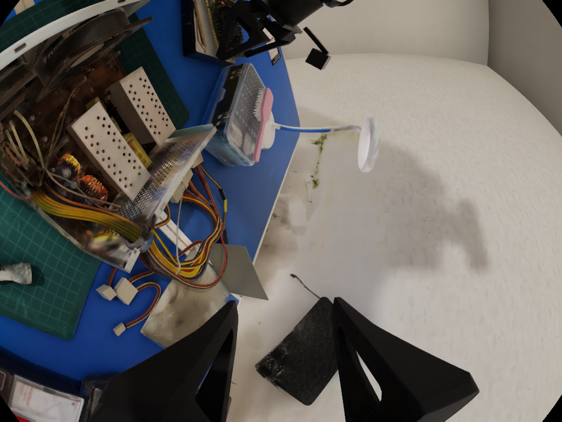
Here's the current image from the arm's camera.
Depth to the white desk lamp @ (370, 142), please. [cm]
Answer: Its depth is about 34.5cm.
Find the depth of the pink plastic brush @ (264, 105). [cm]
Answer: 33.4cm.
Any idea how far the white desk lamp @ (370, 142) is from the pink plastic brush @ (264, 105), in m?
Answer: I'd say 0.180m.
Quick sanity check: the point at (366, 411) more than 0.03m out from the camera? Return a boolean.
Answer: true
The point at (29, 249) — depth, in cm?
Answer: About 9.6cm.
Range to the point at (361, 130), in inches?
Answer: About 16.5in.
